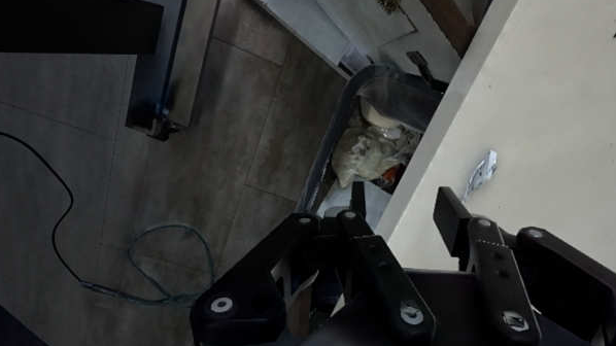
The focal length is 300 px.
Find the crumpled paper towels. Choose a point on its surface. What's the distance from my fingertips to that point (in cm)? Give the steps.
Where the fingertips would meet: at (398, 199), depth ≈ 17.3 cm
Crumpled paper towels: at (379, 163), depth ≈ 71.7 cm
Forward = object depth − fingertip depth = 71.7 − 17.3 = 54.4 cm
Right of the fingertips ≈ 4.3 cm
Down from the fingertips ≈ -4.4 cm
Straight-line distance = √(forward² + right² + down²) = √(54.4² + 4.3² + (-4.4)²) = 54.7 cm
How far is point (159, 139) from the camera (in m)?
1.025
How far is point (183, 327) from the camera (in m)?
1.398
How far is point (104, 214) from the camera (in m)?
1.158
